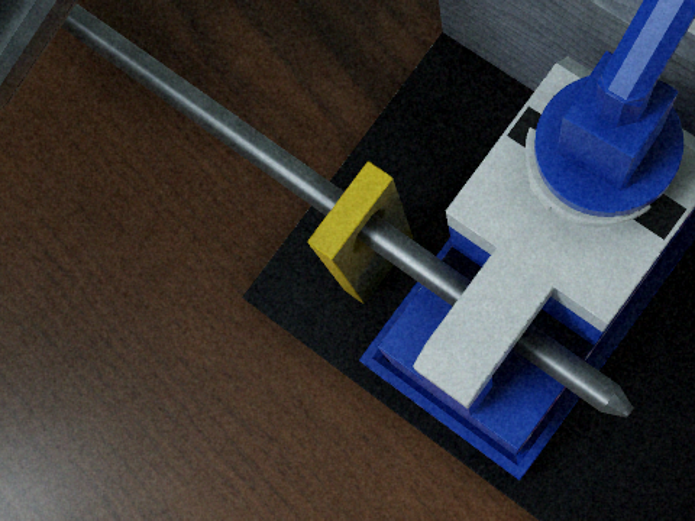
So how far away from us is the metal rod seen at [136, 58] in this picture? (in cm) around 31.8 cm
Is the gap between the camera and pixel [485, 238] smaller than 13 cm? no
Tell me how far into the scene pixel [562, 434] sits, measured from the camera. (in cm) around 34.6 cm
